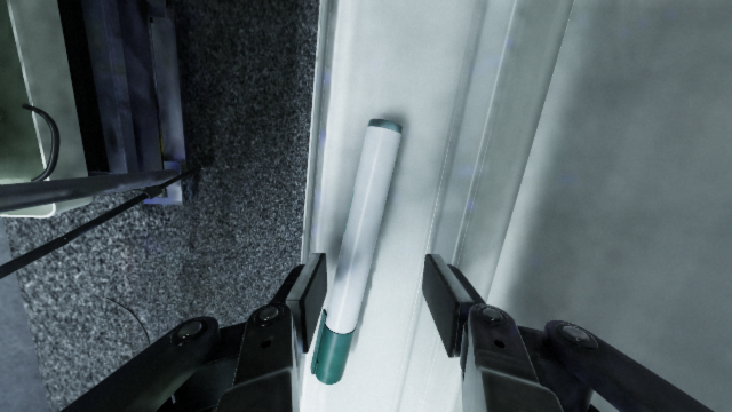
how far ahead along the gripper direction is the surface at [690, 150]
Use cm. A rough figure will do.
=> 13 cm.
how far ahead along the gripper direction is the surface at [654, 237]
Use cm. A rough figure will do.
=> 13 cm.
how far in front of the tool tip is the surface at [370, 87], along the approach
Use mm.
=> 15 mm.
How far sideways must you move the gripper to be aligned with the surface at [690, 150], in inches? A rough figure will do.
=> 13 in to the right.
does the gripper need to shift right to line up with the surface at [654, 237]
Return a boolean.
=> True
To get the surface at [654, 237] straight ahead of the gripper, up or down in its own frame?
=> Down.
